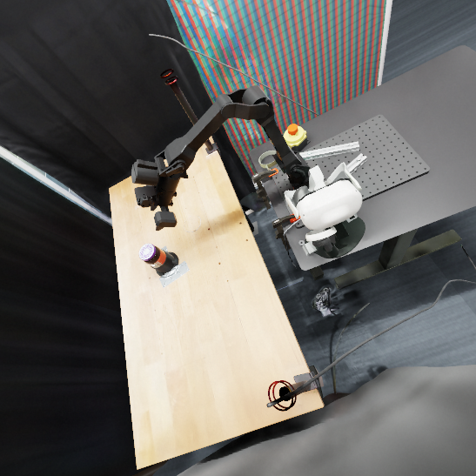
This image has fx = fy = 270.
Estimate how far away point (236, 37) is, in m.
1.247
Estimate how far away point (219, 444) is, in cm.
153.4
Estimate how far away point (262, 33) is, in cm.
126.4
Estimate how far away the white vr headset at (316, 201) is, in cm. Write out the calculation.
Real size ≈ 19.2 cm
Edge pixels: (295, 216), (354, 177)
Size in pixels = sqrt((354 - 295)^2 + (216 - 177)^2) = 71 px
Depth = focal length * real size / size in pixels = 270 * 19.2 / 71 = 73.0 cm
